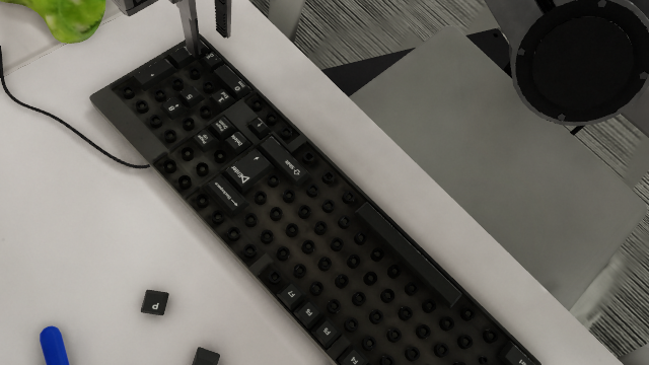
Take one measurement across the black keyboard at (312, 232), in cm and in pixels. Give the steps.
Physical size ≈ 12.8 cm
Endpoints: (260, 287), (357, 186)
Apparent size = sqrt((357 - 260)^2 + (287 - 186)^2) = 140 px
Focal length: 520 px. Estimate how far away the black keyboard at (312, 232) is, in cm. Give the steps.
Depth = focal length * physical size / apparent size = 520 * 12.8 / 140 = 47.5 cm
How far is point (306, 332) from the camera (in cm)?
41.2
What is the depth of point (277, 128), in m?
0.495
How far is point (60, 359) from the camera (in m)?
0.379
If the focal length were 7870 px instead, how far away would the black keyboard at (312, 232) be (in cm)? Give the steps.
Depth = focal length * physical size / apparent size = 7870 * 12.8 / 140 = 719.5 cm
